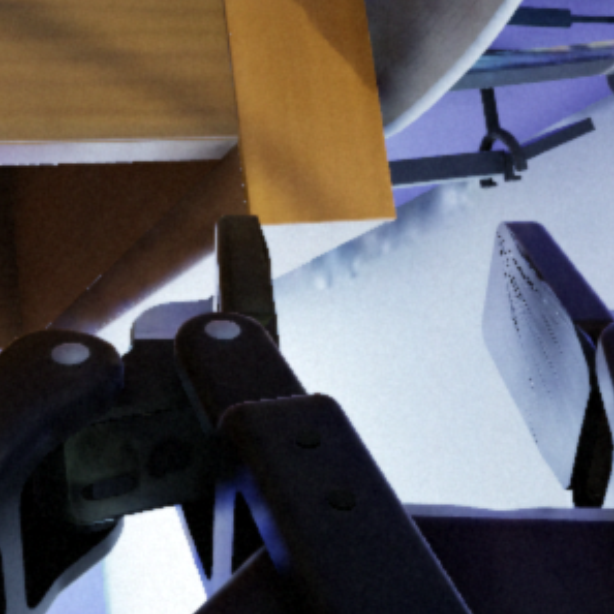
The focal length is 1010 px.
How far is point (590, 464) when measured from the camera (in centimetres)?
13.5

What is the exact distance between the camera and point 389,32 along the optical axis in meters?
0.25

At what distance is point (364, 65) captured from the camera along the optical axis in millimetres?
218

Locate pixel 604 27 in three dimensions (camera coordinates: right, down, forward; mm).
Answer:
(384, -365, 1363)

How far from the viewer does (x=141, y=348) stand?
12.9 centimetres

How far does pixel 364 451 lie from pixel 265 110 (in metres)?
0.12

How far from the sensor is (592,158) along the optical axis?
1.73 meters

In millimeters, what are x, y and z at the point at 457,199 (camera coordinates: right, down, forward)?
(303, -220, 2104)

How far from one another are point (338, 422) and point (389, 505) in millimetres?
12

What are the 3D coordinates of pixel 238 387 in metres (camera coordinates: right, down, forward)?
(-0.008, 0.009, 0.111)

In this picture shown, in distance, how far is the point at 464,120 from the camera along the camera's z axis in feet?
5.60

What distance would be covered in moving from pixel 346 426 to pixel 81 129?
0.11 metres

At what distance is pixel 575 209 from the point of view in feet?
5.83

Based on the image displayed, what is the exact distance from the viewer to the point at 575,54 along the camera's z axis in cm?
109.5

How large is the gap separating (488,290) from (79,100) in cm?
8.5

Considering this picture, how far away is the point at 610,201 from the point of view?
5.564 feet
